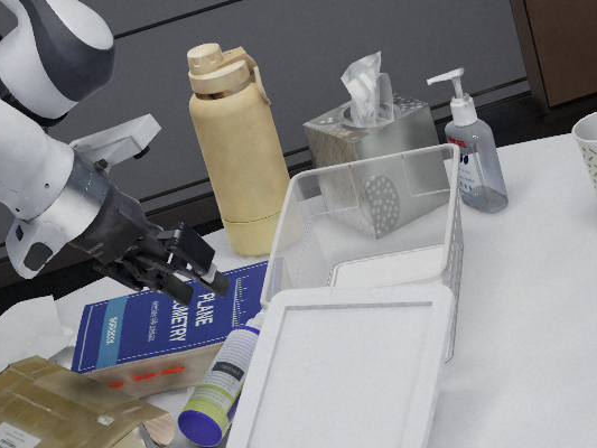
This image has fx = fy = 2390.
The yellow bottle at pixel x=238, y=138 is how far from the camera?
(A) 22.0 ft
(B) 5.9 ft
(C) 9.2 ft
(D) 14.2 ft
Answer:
C
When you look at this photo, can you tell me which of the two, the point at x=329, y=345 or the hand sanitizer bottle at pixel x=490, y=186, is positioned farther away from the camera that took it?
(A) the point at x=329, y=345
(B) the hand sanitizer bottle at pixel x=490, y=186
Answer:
B
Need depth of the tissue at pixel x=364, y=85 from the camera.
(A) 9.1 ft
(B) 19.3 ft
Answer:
A
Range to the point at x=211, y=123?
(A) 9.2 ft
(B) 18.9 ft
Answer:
A
